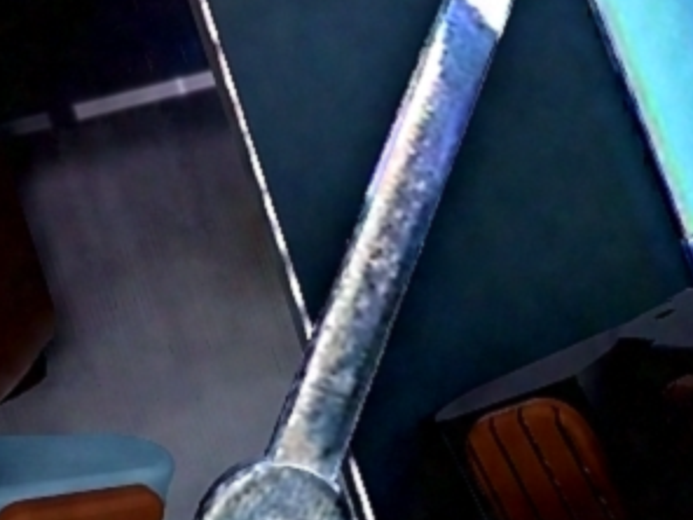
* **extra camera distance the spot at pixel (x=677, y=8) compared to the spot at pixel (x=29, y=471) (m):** 0.027
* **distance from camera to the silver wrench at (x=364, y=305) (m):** 0.087
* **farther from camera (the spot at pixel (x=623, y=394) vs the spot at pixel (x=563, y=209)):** spot at pixel (x=563, y=209)
